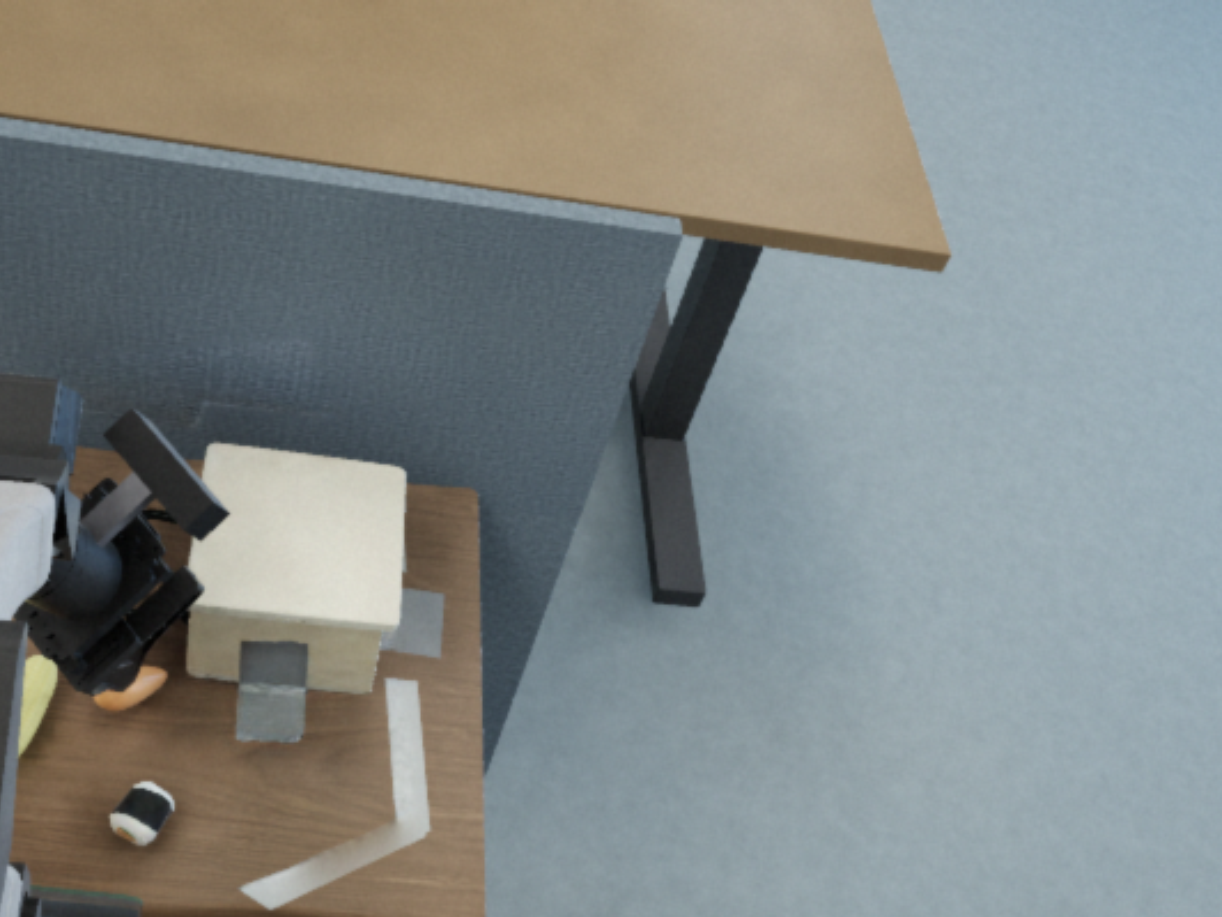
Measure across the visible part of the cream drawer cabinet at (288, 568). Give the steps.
True size ≈ 15.0 cm
Endpoints: (188, 558), (401, 580)
Size in pixels = √((401 - 188)² + (580 - 558)²) = 214 px
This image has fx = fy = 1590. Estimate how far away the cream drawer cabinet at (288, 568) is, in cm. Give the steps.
Depth = focal length · true size / size in pixels = 1590 · 15.0 / 214 = 111.4 cm
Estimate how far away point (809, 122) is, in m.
1.832
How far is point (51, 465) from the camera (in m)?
0.869
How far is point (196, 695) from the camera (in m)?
1.165
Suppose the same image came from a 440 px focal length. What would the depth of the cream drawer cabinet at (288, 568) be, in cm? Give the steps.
Depth = focal length · true size / size in pixels = 440 · 15.0 / 214 = 30.8 cm
